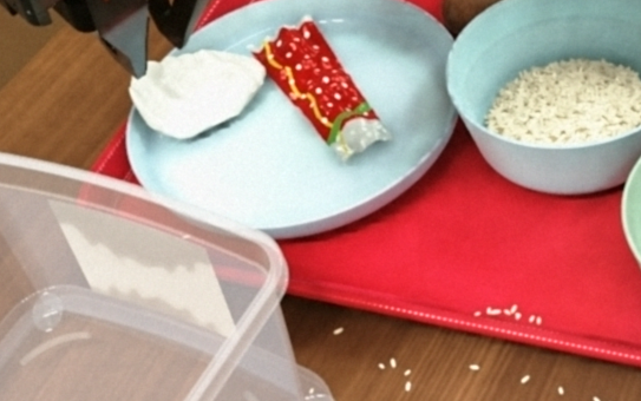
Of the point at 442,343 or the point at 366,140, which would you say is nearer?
the point at 442,343

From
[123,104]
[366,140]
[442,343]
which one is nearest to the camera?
[442,343]

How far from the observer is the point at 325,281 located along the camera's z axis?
0.511m

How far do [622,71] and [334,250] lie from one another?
17.6 centimetres

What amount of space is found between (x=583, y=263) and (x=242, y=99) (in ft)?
0.706

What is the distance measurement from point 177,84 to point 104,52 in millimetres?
116

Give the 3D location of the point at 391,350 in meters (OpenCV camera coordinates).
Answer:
(0.032, 0.069, 0.482)

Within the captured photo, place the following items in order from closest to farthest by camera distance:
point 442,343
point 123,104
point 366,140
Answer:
1. point 442,343
2. point 366,140
3. point 123,104

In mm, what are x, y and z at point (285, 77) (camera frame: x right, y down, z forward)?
(-20, -70, 606)

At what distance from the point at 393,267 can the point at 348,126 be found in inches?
3.53

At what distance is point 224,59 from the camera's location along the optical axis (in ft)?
2.026

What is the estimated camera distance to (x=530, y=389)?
0.450 metres

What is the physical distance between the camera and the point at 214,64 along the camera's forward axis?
0.607m

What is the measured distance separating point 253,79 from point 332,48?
0.181ft

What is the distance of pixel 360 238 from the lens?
0.525 m

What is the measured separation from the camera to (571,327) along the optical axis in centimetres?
46.0

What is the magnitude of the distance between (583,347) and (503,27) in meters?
0.190

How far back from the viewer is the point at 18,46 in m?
0.696

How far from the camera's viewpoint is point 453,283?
492 mm

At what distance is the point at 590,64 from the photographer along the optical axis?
55.4cm

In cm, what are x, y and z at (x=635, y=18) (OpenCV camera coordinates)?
(15.9, -9.2, 53.3)

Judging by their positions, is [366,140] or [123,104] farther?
[123,104]
